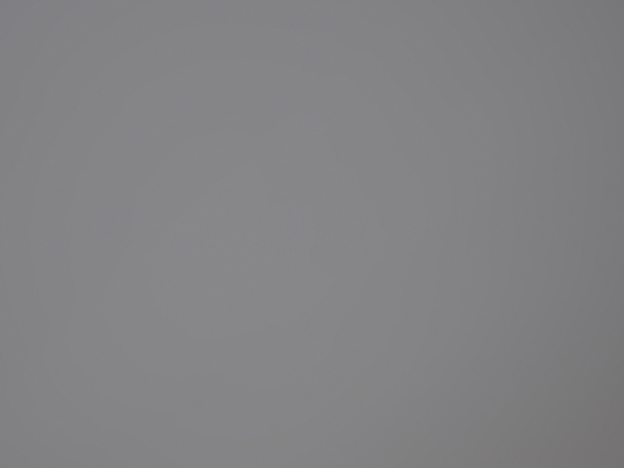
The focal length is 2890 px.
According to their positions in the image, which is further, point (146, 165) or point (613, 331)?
point (613, 331)

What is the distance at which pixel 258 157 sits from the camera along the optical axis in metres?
0.308

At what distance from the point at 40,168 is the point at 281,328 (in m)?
0.050

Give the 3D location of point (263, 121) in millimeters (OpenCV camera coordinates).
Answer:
(-5, -12, 305)

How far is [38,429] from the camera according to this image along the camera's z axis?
12.40 inches

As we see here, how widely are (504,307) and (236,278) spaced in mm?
47

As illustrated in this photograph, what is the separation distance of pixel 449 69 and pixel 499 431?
6.9cm

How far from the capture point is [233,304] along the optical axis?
322 mm

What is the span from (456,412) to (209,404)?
44 millimetres

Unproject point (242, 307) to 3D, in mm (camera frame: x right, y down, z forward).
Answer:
(-8, 8, 323)

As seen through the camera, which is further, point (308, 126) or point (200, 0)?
point (308, 126)

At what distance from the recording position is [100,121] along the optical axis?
0.951 ft

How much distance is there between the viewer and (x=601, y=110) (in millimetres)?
340

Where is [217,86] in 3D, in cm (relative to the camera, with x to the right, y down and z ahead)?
(-1.0, -1.5, 29.7)

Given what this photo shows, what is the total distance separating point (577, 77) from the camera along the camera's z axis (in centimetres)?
33.3

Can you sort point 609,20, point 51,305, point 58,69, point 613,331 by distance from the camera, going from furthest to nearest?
1. point 613,331
2. point 609,20
3. point 51,305
4. point 58,69

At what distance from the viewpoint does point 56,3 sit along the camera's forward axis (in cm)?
27.6

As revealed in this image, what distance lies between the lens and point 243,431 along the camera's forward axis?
1.109ft

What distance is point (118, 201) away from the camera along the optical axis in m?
0.299

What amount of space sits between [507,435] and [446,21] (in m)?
0.078

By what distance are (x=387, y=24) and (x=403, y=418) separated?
2.62 inches

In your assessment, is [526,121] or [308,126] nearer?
[308,126]

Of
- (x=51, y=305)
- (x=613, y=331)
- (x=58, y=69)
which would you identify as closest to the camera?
(x=58, y=69)
